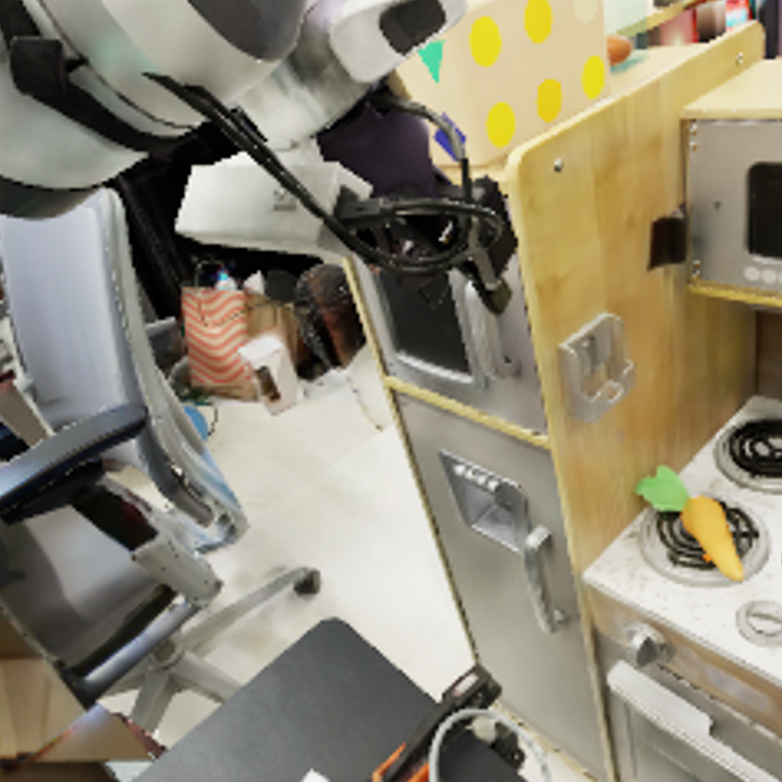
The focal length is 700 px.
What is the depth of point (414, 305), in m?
0.729
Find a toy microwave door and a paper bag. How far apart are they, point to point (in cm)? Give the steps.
Toy microwave door: at (760, 212), depth ≈ 65.7 cm
Paper bag: at (212, 315), depth ≈ 234.7 cm
Offset across the image ≈ 101.9 cm
Depth offset = 234.7 - 65.7 = 169.0 cm
Distance = sqrt(offset across the image^2 + depth offset^2) = sqrt(101.9^2 + 169.0^2) = 197.3 cm
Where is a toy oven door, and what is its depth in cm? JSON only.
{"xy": [671, 744], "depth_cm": 86.9}
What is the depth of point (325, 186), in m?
0.317
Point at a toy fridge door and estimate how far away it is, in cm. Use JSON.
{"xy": [496, 552], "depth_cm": 91.4}
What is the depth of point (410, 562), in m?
1.650
